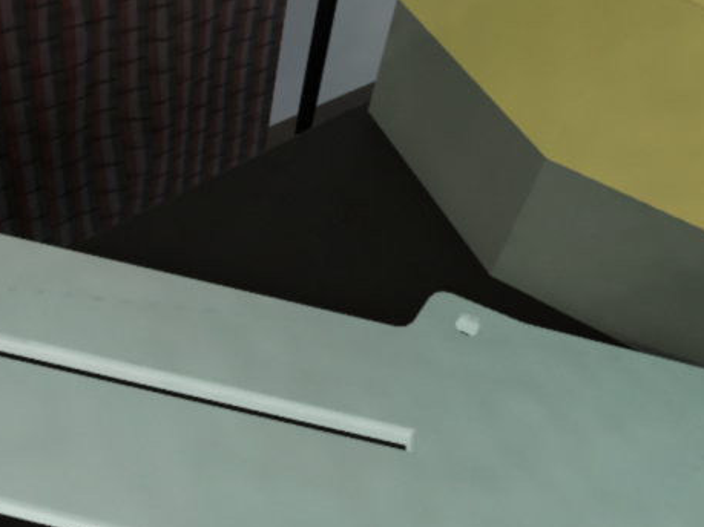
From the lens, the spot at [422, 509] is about 95 mm away.
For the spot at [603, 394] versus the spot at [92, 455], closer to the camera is the spot at [92, 455].
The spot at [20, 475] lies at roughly 86 mm from the camera.
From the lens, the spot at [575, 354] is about 121 mm away.
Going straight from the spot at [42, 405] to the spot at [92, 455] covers 10 mm.
